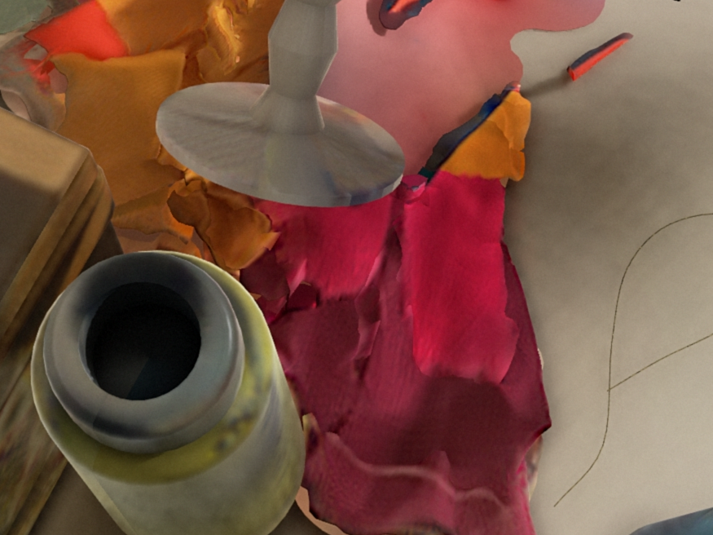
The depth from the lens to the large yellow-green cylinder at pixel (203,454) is 27.5 centimetres.
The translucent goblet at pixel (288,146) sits 31.6 centimetres from the camera.
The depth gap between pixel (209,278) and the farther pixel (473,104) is 22.0 centimetres.
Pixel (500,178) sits 47.8 centimetres from the camera.
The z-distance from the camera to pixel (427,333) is 45.1 centimetres.
